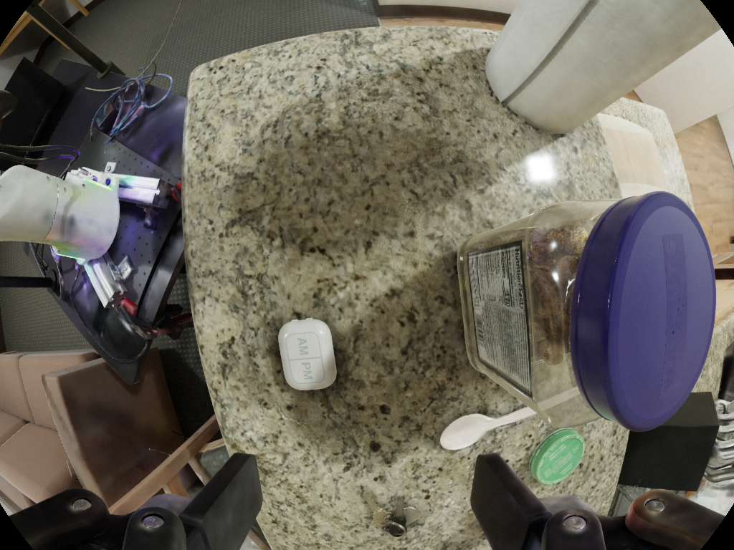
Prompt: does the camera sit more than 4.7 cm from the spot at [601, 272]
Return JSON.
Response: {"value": true}

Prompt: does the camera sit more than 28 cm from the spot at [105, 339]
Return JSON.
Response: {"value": true}

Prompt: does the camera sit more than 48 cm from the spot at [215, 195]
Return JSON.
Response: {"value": false}

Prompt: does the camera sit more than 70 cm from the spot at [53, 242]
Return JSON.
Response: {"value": false}

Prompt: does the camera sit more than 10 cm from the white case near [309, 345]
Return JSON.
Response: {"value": true}

